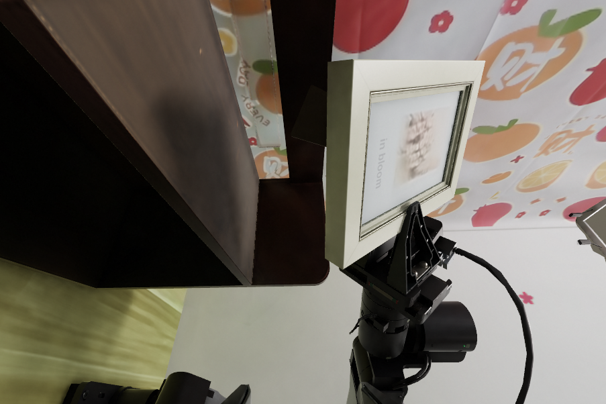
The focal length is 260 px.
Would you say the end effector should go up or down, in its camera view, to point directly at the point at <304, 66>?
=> Up.
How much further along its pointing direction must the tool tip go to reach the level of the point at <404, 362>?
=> Approximately 199 millimeters.
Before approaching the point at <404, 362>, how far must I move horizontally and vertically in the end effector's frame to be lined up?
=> Right by 135 millimeters and down by 105 millimeters.
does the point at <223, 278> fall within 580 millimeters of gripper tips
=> Yes.
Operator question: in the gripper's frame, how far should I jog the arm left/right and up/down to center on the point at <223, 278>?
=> Left by 110 millimeters and down by 27 millimeters.
